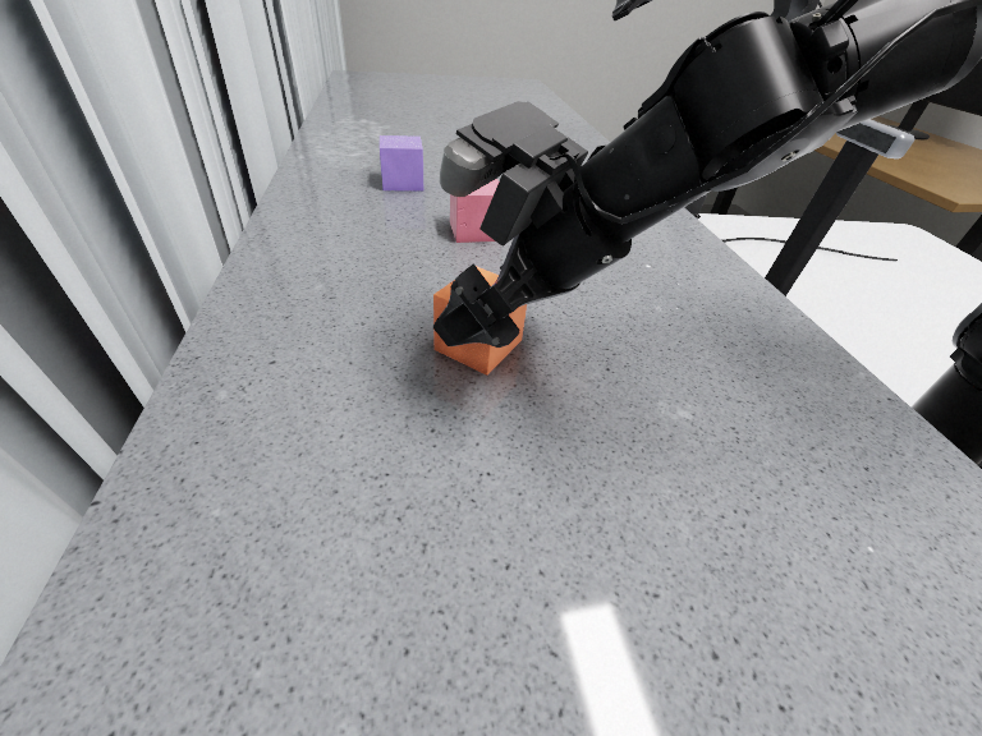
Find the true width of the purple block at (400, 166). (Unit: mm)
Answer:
61
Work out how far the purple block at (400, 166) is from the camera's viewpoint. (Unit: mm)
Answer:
664
